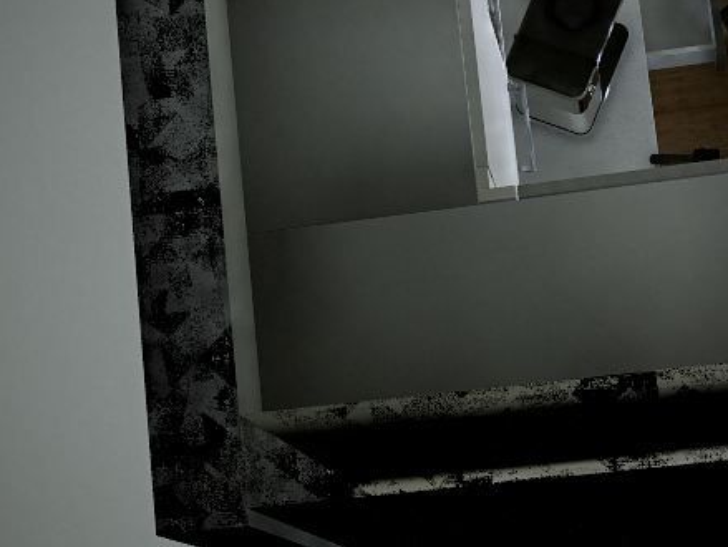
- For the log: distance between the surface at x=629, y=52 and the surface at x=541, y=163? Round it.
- ~31 cm
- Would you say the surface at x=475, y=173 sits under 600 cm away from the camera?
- yes
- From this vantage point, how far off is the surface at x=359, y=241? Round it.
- ~311 cm
